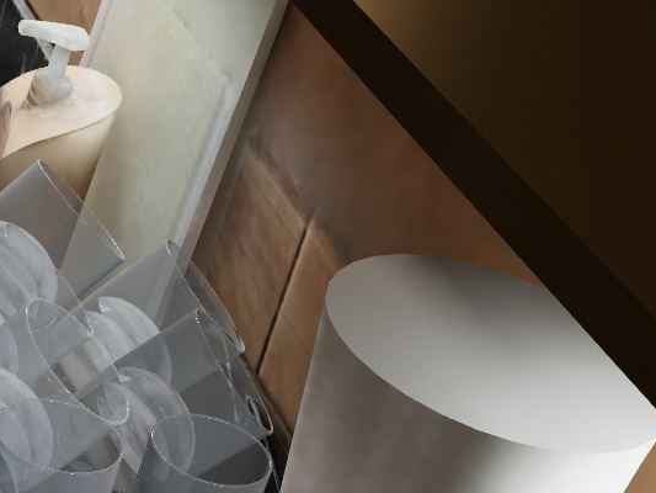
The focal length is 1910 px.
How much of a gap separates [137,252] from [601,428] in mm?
659

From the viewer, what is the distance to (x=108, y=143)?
1289 millimetres

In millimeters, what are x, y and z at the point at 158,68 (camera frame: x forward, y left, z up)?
(1236, 110, 115)

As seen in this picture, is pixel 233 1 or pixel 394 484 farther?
pixel 233 1

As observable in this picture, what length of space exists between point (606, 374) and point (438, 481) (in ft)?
0.26

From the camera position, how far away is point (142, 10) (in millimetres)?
1273

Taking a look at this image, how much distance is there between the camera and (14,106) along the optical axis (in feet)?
4.13

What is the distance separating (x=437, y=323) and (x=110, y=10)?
74.5 centimetres

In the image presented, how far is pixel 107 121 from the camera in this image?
4.054 feet

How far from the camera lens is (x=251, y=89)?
3.699 feet

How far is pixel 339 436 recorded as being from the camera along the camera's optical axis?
606 millimetres

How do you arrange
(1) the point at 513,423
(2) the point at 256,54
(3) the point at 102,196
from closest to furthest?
(1) the point at 513,423 < (2) the point at 256,54 < (3) the point at 102,196

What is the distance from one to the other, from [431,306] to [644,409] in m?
0.08

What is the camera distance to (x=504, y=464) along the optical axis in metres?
0.58

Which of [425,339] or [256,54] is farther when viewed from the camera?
[256,54]

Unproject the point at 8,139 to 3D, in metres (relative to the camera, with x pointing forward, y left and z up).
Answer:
(1.224, 0.205, 0.068)

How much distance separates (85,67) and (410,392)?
807mm

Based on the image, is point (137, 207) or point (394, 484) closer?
point (394, 484)

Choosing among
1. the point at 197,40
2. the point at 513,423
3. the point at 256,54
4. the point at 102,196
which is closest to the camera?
the point at 513,423

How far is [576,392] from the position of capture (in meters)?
0.61

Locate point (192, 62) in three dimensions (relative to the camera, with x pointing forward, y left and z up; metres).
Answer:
(1.192, 0.085, 0.115)

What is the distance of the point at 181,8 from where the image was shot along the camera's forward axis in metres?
1.22

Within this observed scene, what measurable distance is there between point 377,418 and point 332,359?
0.088 feet
